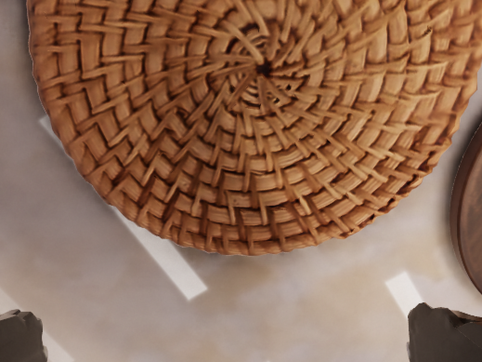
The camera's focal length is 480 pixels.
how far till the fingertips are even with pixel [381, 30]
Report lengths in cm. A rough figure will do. 4 centimetres.
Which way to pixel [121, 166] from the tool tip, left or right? Left.
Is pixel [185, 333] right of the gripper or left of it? Left.
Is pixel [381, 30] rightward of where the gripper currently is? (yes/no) Yes.
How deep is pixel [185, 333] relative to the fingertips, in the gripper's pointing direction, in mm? 33 millimetres.
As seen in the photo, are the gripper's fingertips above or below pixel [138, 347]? Above.
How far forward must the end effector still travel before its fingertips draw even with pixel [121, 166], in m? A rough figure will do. 0.04 metres.
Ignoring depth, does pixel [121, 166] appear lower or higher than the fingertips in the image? Higher.
